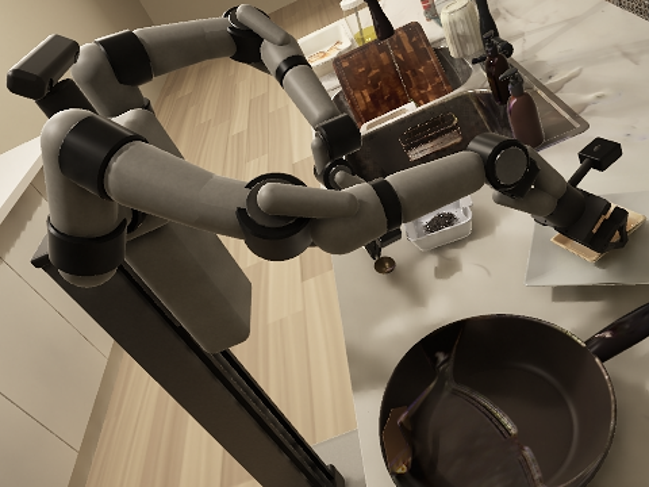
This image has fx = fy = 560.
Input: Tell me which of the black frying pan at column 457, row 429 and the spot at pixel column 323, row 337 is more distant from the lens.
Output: The spot at pixel column 323, row 337 is further.
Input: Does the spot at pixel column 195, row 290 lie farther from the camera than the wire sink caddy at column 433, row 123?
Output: no
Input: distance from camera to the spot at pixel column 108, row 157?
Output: 64.7 centimeters from the camera.
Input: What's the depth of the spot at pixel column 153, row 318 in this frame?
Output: Estimated at 100.6 centimeters.
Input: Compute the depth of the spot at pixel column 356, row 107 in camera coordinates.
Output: Roughly 173.8 centimeters.
